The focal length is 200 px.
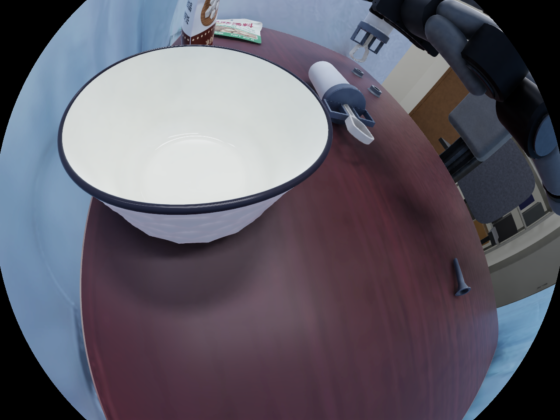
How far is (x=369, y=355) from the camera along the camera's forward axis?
0.098 m

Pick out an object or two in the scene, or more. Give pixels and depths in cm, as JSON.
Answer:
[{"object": "white bowl", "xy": [227, 138], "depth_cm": 13.3}]

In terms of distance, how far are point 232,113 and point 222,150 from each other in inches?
1.11

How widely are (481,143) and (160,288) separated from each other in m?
0.675

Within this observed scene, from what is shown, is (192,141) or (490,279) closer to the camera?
(192,141)

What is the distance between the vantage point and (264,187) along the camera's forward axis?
116mm

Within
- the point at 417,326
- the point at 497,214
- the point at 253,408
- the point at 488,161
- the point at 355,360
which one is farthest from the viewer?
the point at 488,161

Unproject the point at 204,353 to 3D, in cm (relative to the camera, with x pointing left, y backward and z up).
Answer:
(3.7, -7.4, -7.0)

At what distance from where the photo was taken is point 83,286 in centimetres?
6.2

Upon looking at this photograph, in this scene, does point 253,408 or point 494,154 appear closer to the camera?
point 253,408

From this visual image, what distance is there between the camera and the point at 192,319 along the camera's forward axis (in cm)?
8.0

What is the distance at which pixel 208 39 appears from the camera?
0.566ft

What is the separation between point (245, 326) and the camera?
0.287 ft

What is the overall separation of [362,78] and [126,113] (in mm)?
583

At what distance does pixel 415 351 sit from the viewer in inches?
4.25

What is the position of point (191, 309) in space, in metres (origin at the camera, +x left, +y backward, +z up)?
(0.044, -0.082, -0.049)

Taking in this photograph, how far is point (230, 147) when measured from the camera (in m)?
0.133

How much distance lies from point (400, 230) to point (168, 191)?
0.195m
